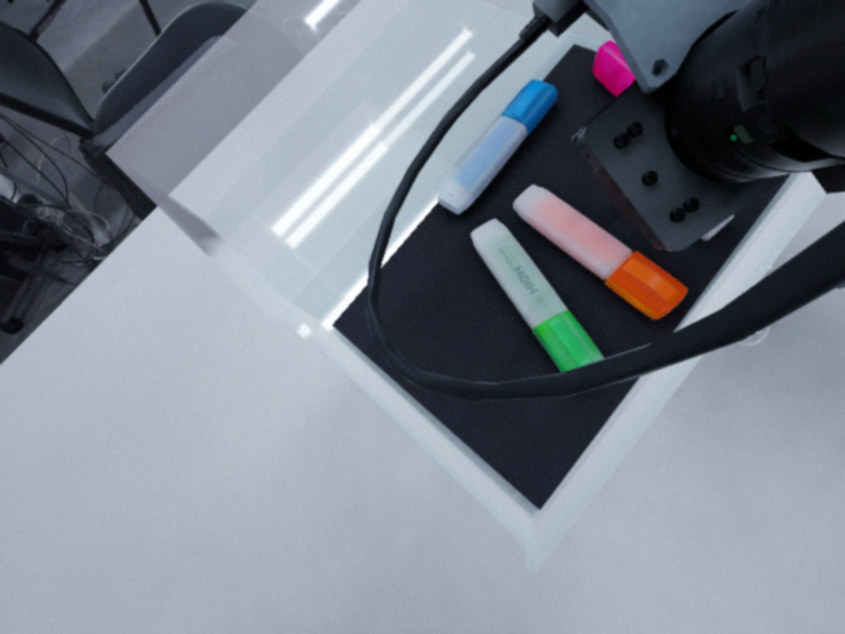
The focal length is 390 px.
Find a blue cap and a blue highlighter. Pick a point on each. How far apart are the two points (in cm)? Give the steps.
Blue cap: pixel (523, 106), depth ≈ 28.1 cm
Blue highlighter: pixel (504, 146), depth ≈ 27.9 cm
Offset across the image ≈ 3.3 cm
Depth offset = 28.1 − 27.9 = 0.2 cm
Distance = √(offset across the image² + depth offset²) = √(3.3² + 0.2²) = 3.3 cm
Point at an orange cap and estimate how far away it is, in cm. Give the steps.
Location: (659, 284)
Edges: (632, 305), (661, 267)
Apparent span = √((661 − 632)² + (305 − 267)²) = 48 px
Real span ≈ 2.7 cm
Depth = focal length × real span / apparent span = 390 × 2.7 / 48 = 21.9 cm
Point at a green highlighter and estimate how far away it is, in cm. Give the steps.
Location: (535, 297)
Edges: (499, 285), (532, 261)
Apparent span = √((532 − 499)² + (285 − 261)²) = 41 px
Real span ≈ 2.5 cm
Depth = focal length × real span / apparent span = 390 × 2.5 / 41 = 23.8 cm
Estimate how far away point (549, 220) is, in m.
0.254
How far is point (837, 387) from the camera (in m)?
0.210
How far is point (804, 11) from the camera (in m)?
0.087
